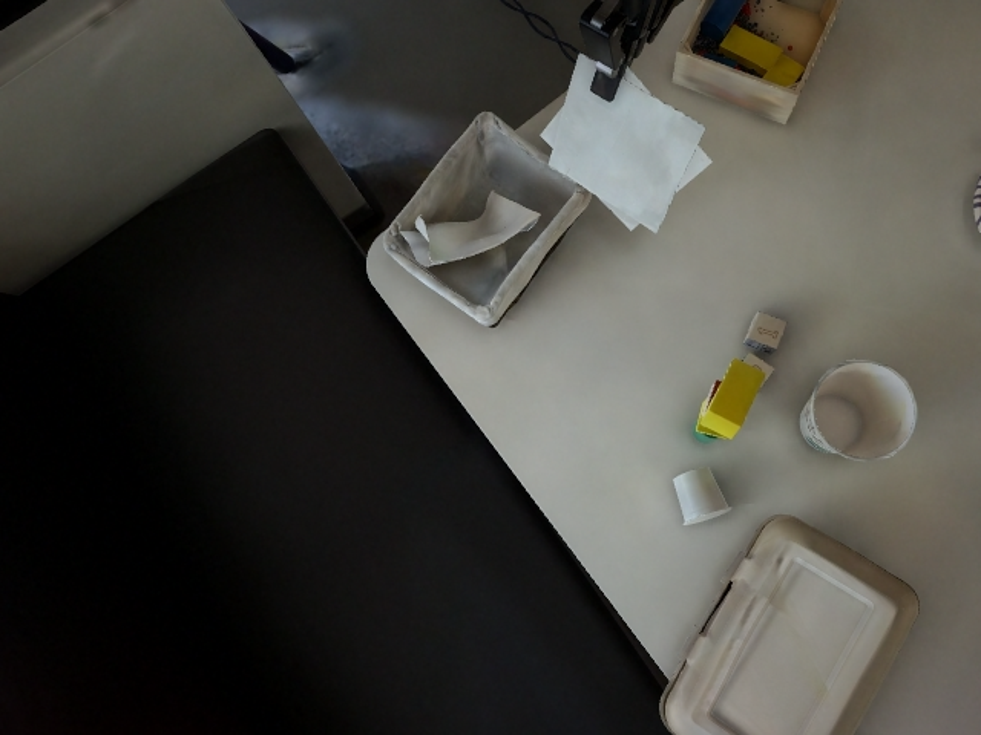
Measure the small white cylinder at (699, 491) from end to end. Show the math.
True size ≈ 5.0 cm
Edges: (692, 470), (708, 518)
Size in pixels = sqrt((708 - 692)^2 + (518 - 470)^2) = 51 px
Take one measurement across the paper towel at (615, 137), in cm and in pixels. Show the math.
True size ≈ 12.6 cm
Edges: (565, 98), (680, 188)
Size in pixels = sqrt((680 - 565)^2 + (188 - 98)^2) = 146 px
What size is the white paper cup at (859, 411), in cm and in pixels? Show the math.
True size ≈ 9.0 cm
Edges: (847, 457), (875, 359)
Size in pixels = sqrt((875 - 847)^2 + (457 - 359)^2) = 102 px
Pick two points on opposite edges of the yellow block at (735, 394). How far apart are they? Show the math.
True size ≈ 6.3 cm
Edges: (717, 431), (750, 366)
Size in pixels = sqrt((750 - 717)^2 + (431 - 366)^2) = 73 px
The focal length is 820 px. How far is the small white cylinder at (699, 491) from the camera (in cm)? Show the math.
Distance = focal length * true size / size in pixels = 820 * 5.0 / 51 = 80.4 cm
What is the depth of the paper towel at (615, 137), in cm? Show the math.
Distance = focal length * true size / size in pixels = 820 * 12.6 / 146 = 70.8 cm
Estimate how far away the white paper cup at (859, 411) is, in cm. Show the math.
Distance = focal length * true size / size in pixels = 820 * 9.0 / 102 = 72.4 cm
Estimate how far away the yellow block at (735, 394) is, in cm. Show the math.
Distance = focal length * true size / size in pixels = 820 * 6.3 / 73 = 70.8 cm
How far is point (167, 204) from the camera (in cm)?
125.7
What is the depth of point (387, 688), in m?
1.076
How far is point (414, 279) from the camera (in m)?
0.906
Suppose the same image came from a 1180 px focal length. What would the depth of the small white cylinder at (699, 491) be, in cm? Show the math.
Distance = focal length * true size / size in pixels = 1180 * 5.0 / 51 = 115.7 cm
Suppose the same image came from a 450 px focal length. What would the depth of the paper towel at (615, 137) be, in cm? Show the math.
Distance = focal length * true size / size in pixels = 450 * 12.6 / 146 = 38.8 cm
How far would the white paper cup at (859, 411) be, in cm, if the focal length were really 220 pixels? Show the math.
Distance = focal length * true size / size in pixels = 220 * 9.0 / 102 = 19.4 cm
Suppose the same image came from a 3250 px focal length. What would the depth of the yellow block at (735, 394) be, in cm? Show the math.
Distance = focal length * true size / size in pixels = 3250 * 6.3 / 73 = 280.5 cm
